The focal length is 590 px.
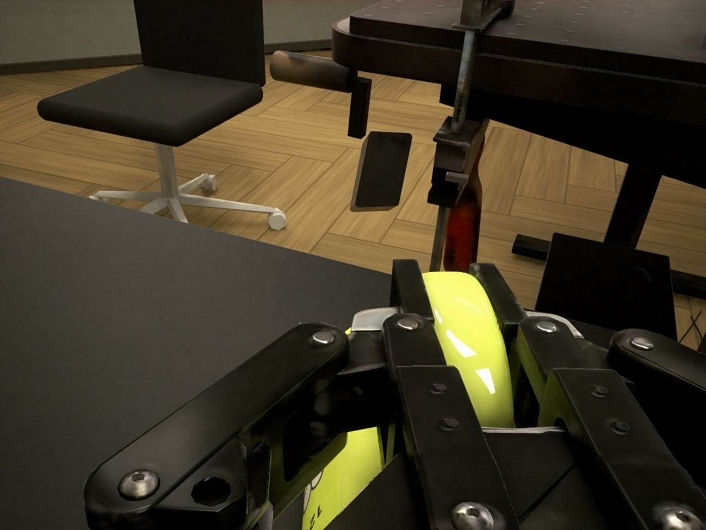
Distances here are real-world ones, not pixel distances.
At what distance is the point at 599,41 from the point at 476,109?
0.094 meters

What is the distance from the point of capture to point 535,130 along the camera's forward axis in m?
0.416

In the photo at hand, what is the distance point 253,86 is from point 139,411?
1591 mm

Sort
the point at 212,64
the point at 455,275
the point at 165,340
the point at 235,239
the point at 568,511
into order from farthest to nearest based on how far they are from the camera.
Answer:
1. the point at 212,64
2. the point at 235,239
3. the point at 165,340
4. the point at 455,275
5. the point at 568,511

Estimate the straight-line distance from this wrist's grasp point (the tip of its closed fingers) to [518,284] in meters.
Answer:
1.630

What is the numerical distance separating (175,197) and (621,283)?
1.306 metres

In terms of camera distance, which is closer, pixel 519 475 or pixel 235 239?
pixel 519 475

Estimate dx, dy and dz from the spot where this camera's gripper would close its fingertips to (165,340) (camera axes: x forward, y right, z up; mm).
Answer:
(141, -125, -32)

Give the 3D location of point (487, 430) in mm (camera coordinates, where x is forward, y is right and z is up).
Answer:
(101, 23, -28)

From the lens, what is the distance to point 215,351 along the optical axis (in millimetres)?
308

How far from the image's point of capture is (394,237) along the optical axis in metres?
1.937

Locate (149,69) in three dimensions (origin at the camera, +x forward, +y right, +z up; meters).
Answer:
(1.838, -0.634, 0.607)

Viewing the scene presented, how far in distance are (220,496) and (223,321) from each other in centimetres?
25.0

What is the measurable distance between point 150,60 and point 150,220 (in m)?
1.649

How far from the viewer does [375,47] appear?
0.367 metres

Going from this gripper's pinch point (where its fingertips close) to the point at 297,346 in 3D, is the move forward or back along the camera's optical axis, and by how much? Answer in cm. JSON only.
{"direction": "back", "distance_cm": 5.5}

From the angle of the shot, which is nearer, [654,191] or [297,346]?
[297,346]

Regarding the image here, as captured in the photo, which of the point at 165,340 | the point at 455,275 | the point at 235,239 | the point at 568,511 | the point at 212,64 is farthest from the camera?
the point at 212,64

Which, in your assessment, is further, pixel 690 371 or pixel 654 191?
pixel 654 191

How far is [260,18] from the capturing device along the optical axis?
1.673 m

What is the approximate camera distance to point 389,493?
8.6cm

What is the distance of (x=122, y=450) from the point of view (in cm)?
8.9

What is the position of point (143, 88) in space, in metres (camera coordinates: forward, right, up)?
(1.678, -0.596, 0.502)

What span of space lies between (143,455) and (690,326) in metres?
1.774

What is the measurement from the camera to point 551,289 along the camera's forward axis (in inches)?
39.75

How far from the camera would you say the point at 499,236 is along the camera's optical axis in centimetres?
197.0

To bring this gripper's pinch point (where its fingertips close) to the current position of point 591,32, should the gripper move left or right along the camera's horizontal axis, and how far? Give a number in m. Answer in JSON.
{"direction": "right", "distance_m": 0.118}
